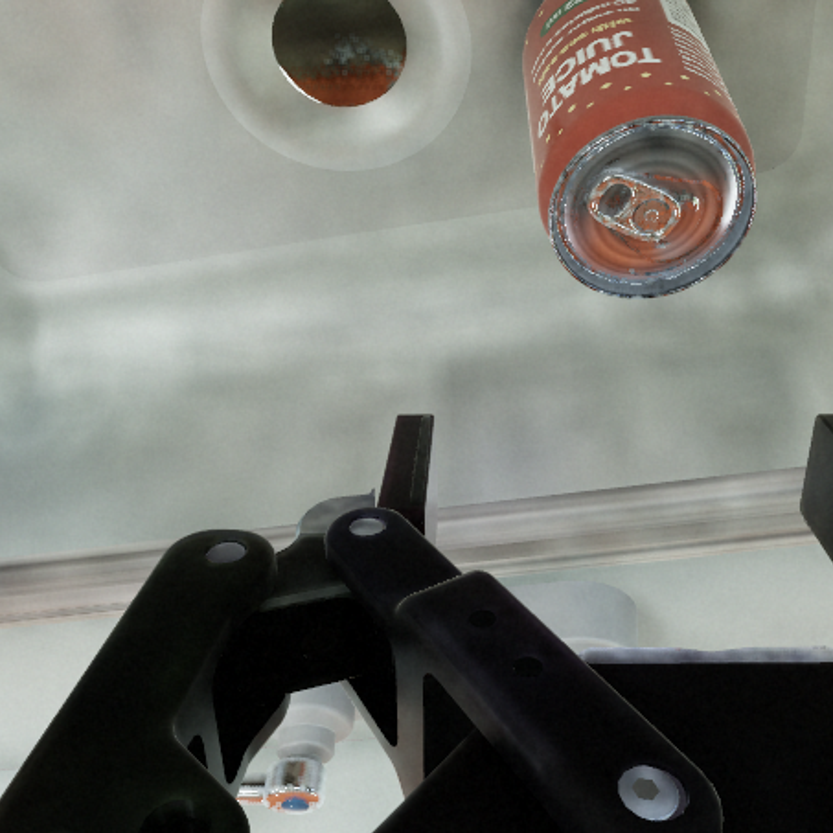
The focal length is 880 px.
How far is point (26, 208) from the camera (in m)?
0.341
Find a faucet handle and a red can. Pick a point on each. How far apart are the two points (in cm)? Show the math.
Faucet handle: at (300, 789), depth ≈ 30.5 cm
Red can: at (662, 131), depth ≈ 21.4 cm
Gap across the image ≈ 22.3 cm
Depth gap = 30.5 - 21.4 = 9.1 cm
Total distance = sqrt(gap across the image^2 + depth gap^2) = sqrt(22.3^2 + 9.1^2) = 24.1 cm
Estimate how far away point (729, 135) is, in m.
0.217
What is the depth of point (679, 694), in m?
0.094
